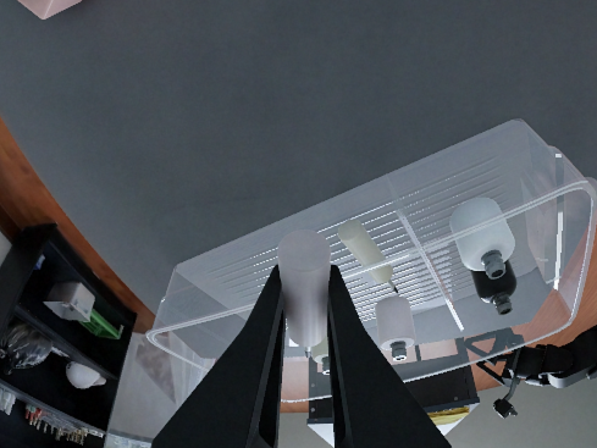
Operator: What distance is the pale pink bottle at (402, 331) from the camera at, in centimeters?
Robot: 25.3
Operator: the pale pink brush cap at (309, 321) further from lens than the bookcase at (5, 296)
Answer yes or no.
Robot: No.
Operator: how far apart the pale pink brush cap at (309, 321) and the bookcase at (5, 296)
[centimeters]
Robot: 158.9
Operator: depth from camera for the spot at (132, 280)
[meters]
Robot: 0.279
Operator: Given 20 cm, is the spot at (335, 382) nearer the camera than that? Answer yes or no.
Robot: Yes.
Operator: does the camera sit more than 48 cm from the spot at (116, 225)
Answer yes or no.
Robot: No.
